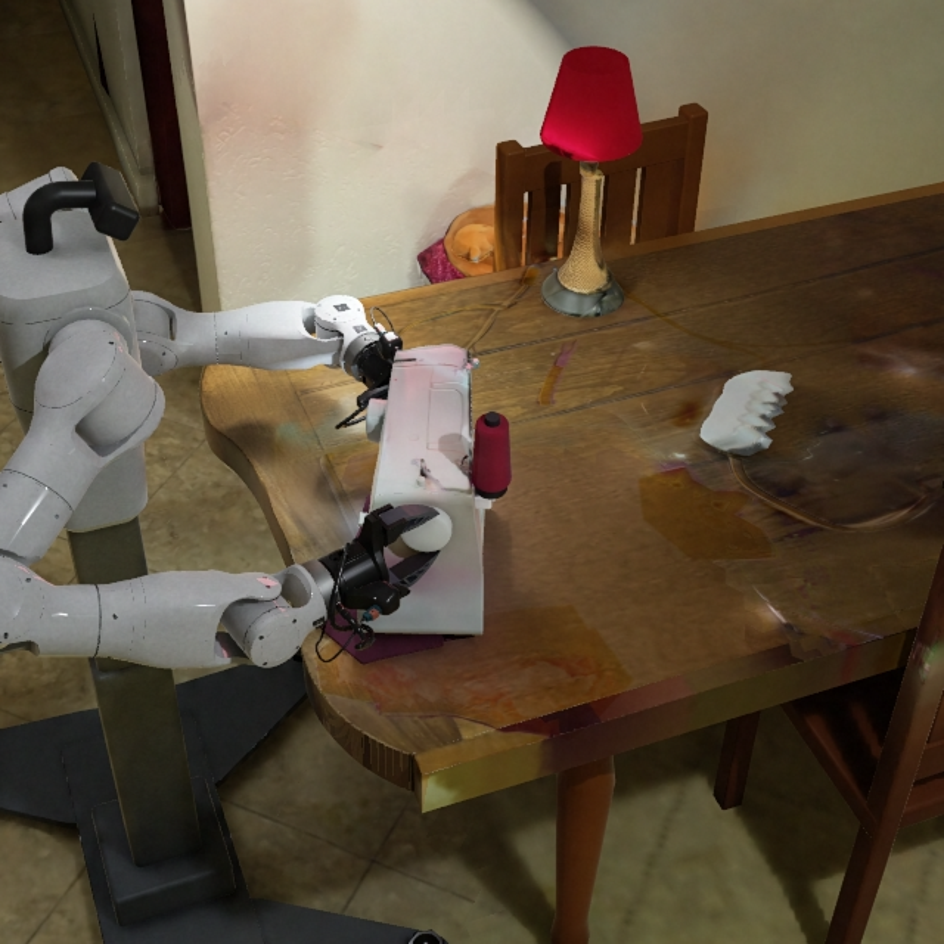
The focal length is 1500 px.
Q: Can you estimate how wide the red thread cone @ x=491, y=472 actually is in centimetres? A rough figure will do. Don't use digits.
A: five centimetres
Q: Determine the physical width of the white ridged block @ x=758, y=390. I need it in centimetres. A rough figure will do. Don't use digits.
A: nine centimetres
